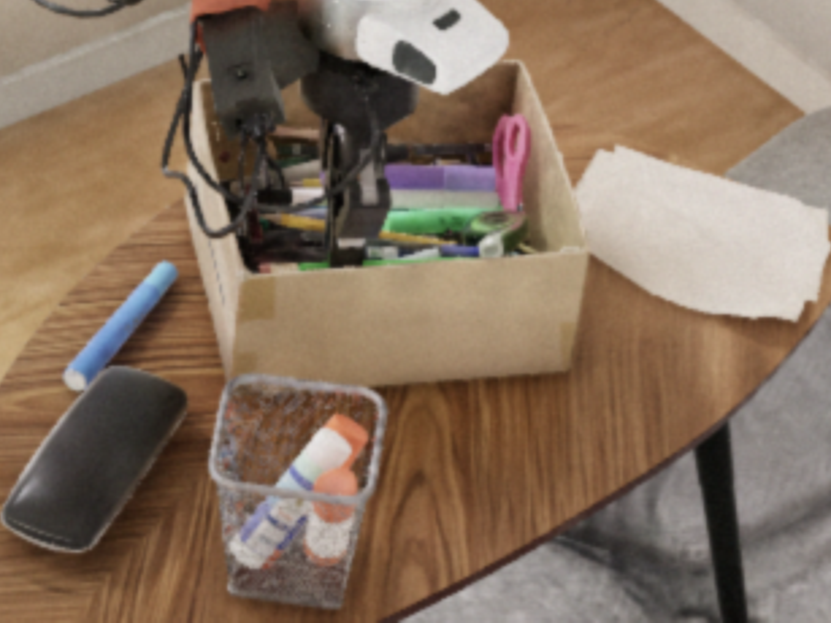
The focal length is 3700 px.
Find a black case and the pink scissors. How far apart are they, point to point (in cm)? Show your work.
Black case: pixel (147, 413), depth ≈ 231.9 cm
Pink scissors: pixel (510, 177), depth ≈ 249.8 cm
Offset in the image plane ≈ 26.6 cm
Depth offset = 249.8 - 231.9 = 17.9 cm
Total distance = √(offset in the image plane² + depth offset²) = √(26.6² + 17.9²) = 32.1 cm
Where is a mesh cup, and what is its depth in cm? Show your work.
Position in the image: (328, 594)
Opposite edges: (274, 601), (306, 379)
Size in pixels = √((306 - 274)² + (601 - 379)²) = 224 px
Actual size ≈ 13.6 cm
Distance from the camera = focal length × actual size / size in pixels = 3700 × 13.6 / 224 = 224.6 cm
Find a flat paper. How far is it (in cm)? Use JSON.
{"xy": [640, 209], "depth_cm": 257.7}
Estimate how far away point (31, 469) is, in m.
2.27
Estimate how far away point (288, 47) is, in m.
2.26
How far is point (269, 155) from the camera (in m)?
2.46
